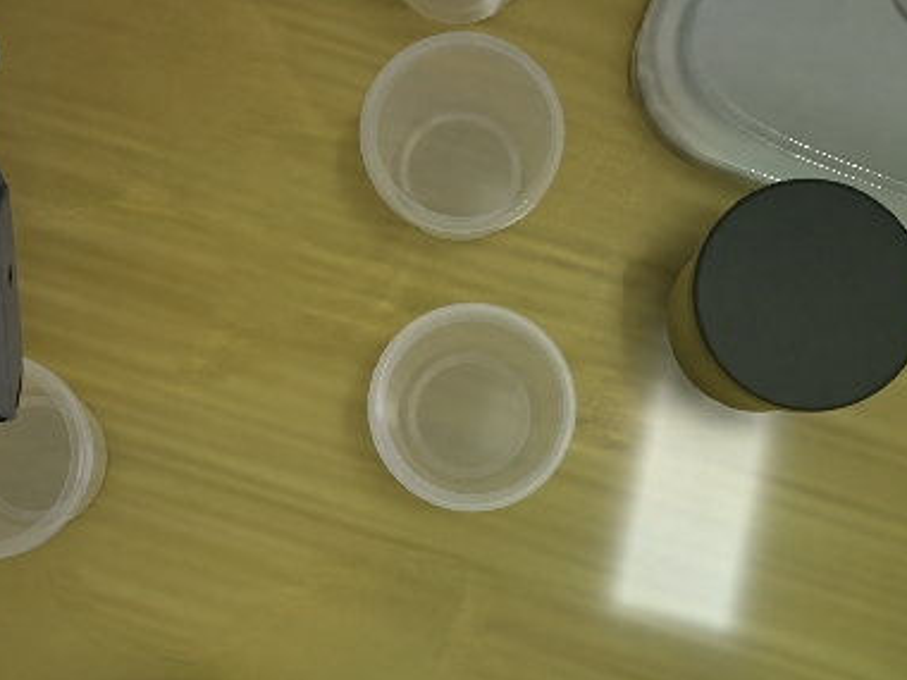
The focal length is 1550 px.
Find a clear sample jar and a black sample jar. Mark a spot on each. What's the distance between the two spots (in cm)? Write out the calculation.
Clear sample jar: pixel (454, 165), depth ≈ 43.2 cm
Black sample jar: pixel (841, 323), depth ≈ 40.9 cm
Gap across the image ≈ 11.1 cm
Depth gap = 43.2 - 40.9 = 2.3 cm
Total distance = √(gap across the image² + depth gap²) = √(11.1² + 2.3²) = 11.3 cm
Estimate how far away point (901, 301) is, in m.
0.41
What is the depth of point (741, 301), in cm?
41.0
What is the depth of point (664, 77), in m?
0.48
